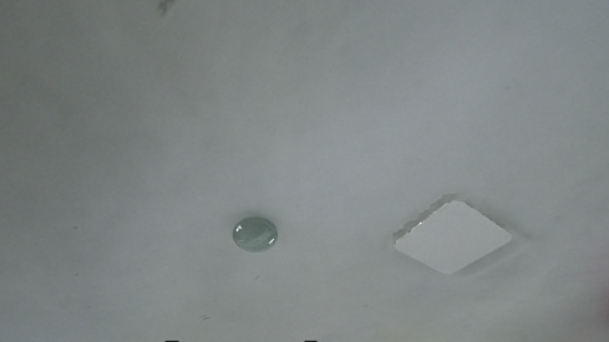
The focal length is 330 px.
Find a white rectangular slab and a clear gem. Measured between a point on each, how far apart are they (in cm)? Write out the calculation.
White rectangular slab: pixel (461, 239), depth ≈ 13.9 cm
Clear gem: pixel (252, 236), depth ≈ 12.8 cm
Gap across the image ≈ 8.7 cm
Depth gap = 13.9 - 12.8 = 1.1 cm
Straight-line distance = √(gap across the image² + depth gap²) = √(8.7² + 1.1²) = 8.8 cm
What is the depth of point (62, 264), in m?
0.15
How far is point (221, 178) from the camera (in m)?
0.12
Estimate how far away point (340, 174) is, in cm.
12.0
